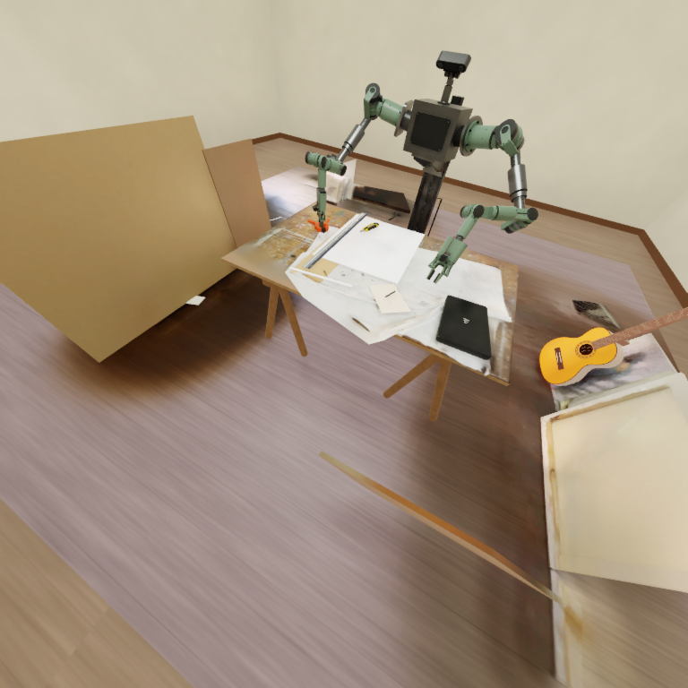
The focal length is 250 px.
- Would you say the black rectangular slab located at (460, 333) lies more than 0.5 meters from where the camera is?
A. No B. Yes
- B
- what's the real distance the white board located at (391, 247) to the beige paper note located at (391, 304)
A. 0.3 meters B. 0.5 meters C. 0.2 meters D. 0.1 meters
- B
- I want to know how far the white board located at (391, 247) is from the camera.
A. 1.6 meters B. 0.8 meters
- A
